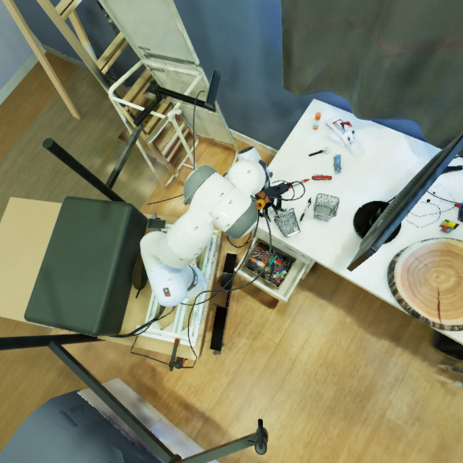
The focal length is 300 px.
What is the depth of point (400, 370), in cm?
178.8
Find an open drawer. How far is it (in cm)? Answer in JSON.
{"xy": [270, 291], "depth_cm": 159.5}
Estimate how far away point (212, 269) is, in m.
1.364
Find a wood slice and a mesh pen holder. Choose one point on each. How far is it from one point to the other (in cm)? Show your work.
Wood slice: pixel (431, 268), depth ≈ 118.3 cm
Mesh pen holder: pixel (317, 208), depth ≈ 140.4 cm
Difference in the image plane ≈ 44.4 cm
Depth difference = 140.4 − 118.3 = 22.1 cm
Straight-line distance = √(difference in the image plane² + depth difference²) = √(44.4² + 22.1²) = 49.6 cm
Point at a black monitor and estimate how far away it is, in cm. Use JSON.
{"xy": [387, 215], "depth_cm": 98.2}
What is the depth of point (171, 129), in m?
2.554
